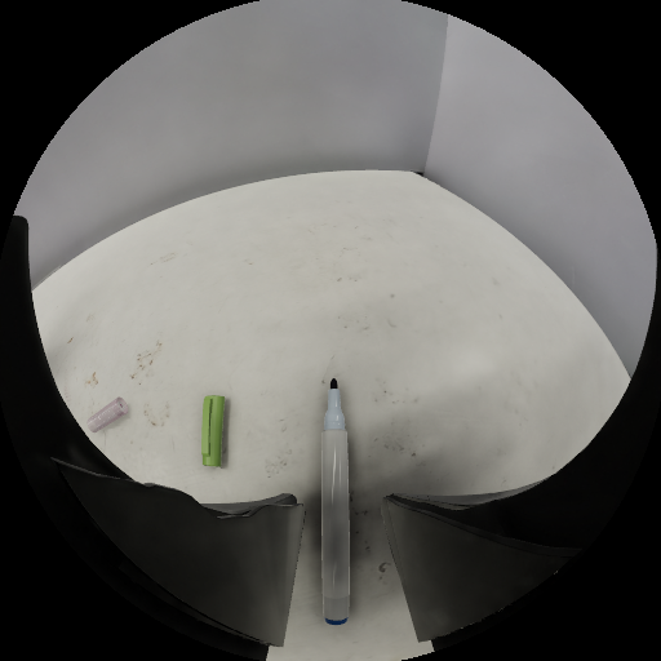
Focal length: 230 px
Q: How far do you reckon the green pen cap at (211, 430) is from the white pen at (333, 427)? Round it.
A: 7 centimeters
Q: How far do you reckon the pale purple pen cap at (94, 424) is from pixel (216, 408)? Round it.
A: 11 centimeters
Q: How far do you reckon pixel (214, 447) is from pixel (337, 531)? Round it.
A: 7 centimeters
